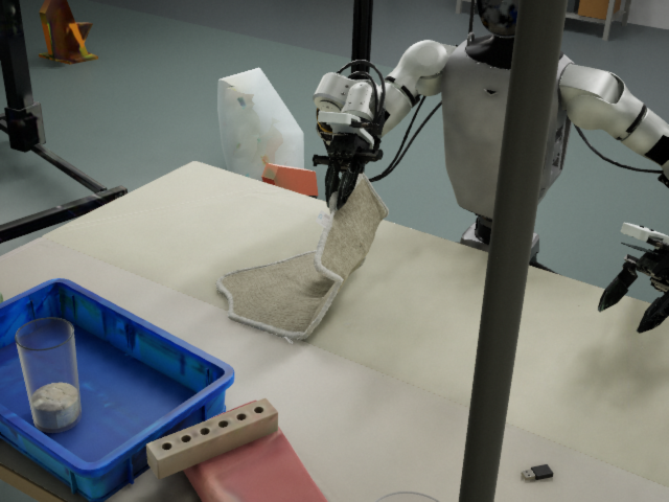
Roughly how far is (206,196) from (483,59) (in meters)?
0.59

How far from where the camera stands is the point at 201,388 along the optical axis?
116.4cm

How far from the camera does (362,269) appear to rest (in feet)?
4.83

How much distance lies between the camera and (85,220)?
1.59 m

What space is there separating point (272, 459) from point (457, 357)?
0.37m

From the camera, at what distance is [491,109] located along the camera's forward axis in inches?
56.14

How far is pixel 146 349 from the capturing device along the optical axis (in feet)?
3.98

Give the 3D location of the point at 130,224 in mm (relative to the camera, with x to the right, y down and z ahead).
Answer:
(-365, -48, 1583)

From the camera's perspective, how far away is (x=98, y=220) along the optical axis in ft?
5.23

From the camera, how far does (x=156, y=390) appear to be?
3.853 ft

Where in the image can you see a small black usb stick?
(537, 470)

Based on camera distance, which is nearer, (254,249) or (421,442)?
(421,442)

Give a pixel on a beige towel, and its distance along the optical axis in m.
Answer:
(275, 307), 1.344 m

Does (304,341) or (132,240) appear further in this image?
(132,240)

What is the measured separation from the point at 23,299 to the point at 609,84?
93.3 centimetres

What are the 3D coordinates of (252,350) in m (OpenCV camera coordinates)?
(-0.117, 0.142, 1.263)

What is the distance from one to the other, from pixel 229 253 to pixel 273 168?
1632 millimetres

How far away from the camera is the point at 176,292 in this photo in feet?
4.56

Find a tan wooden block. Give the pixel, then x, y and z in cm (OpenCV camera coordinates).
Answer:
(203, 437), at (-14.8, 21.0, 99.7)

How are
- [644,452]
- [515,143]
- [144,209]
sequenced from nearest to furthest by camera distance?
[515,143]
[644,452]
[144,209]

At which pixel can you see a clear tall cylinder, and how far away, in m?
(49, 366), 1.043 m
